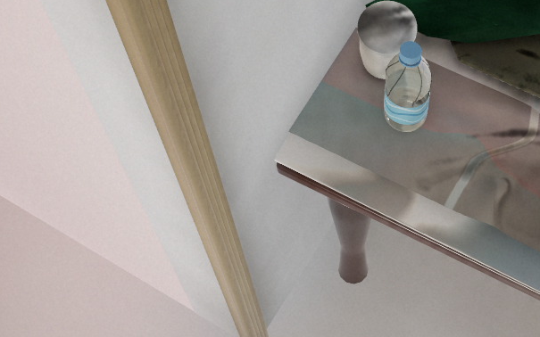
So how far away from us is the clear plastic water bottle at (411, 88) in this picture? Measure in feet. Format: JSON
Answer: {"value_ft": 6.1}
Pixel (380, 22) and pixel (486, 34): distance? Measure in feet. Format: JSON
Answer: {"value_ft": 0.6}
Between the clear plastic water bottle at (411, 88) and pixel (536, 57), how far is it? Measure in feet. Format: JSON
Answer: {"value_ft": 0.9}
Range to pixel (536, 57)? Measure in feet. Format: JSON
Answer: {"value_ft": 6.6}
